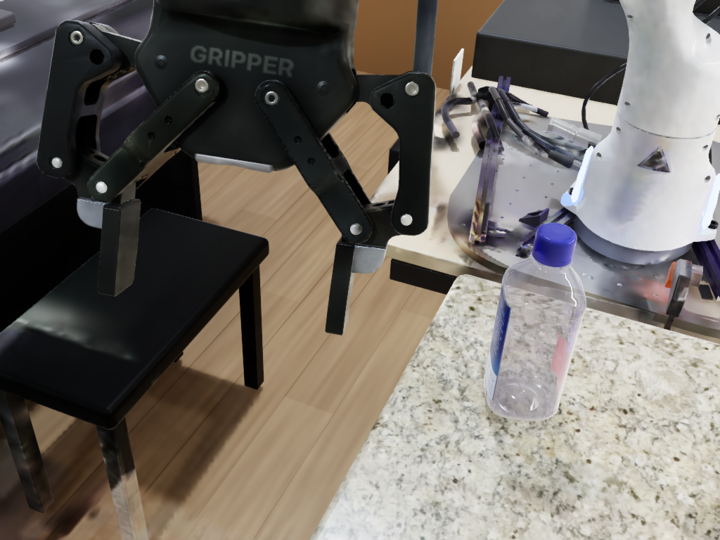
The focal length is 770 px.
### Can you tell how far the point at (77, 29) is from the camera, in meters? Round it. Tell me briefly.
Looks like 0.3 m.

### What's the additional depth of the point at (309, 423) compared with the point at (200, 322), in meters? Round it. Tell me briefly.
The gap is 0.4 m.

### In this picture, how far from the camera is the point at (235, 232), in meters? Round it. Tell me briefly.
Approximately 1.6 m.

